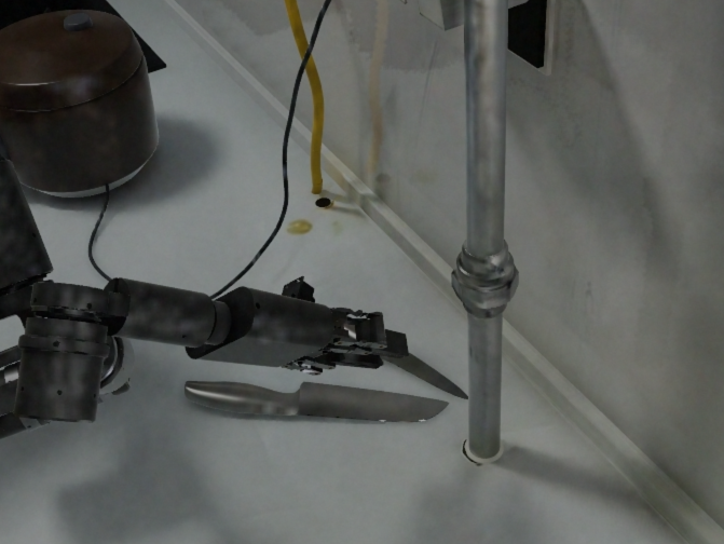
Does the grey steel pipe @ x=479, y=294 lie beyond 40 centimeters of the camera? Yep
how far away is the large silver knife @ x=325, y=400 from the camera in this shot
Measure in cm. Looking through the camera, the large silver knife @ x=325, y=400 is about 116.6 centimeters away.
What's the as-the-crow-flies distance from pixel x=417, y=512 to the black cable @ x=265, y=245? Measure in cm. A string stretched from pixel x=417, y=512 to the black cable @ x=265, y=245 would measure 33.9 centimeters.
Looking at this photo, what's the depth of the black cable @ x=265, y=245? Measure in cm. The picture puts the black cable @ x=265, y=245 at a depth of 116.5 centimeters.
